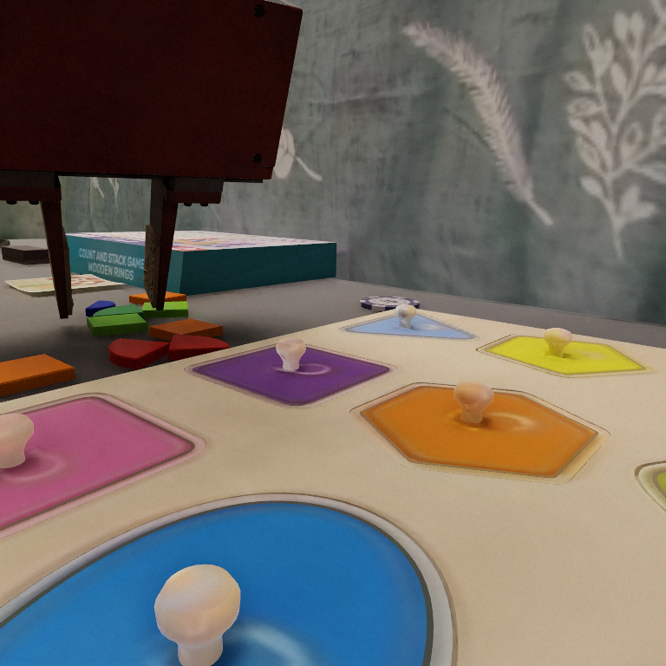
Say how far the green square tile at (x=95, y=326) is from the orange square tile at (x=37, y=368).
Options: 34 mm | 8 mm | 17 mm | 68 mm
68 mm
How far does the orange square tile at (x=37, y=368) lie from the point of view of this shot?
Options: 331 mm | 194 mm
194 mm
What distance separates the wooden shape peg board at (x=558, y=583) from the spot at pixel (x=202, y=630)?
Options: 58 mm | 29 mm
58 mm
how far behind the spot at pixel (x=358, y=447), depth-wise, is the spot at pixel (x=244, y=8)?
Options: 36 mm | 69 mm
69 mm
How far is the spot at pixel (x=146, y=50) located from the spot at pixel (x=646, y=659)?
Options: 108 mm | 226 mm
226 mm
